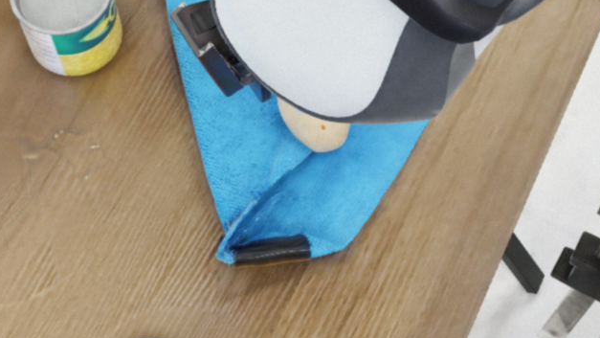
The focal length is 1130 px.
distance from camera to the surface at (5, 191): 72 cm
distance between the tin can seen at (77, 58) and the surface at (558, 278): 34 cm
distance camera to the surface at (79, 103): 75 cm
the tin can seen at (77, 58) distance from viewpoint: 74 cm
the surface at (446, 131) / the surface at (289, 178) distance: 11 cm
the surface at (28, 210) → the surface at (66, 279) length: 5 cm
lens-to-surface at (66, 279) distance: 70 cm
